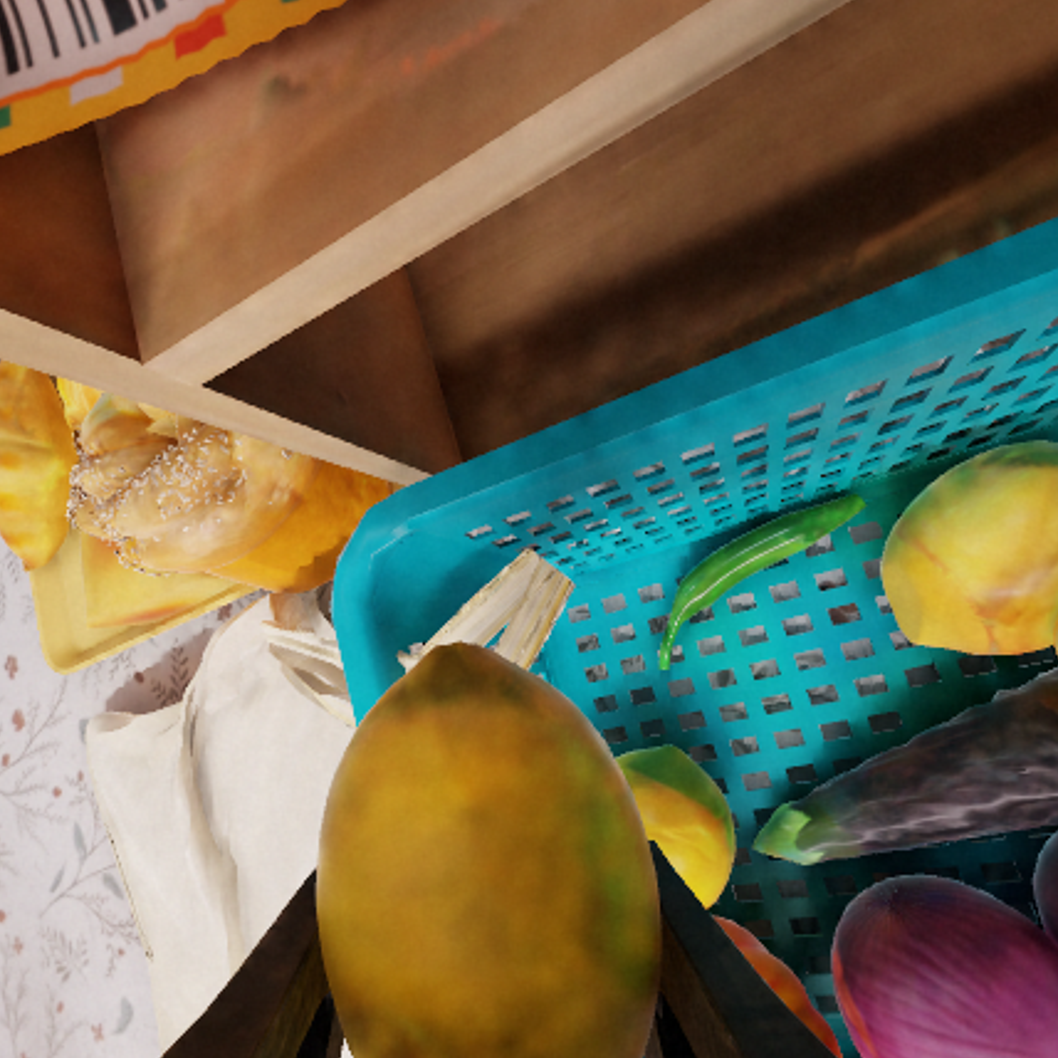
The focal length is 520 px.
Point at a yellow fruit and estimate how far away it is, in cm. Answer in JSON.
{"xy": [423, 913], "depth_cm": 5.7}
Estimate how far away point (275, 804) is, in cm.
25.3
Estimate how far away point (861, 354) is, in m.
0.113
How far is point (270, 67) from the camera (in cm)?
9.0
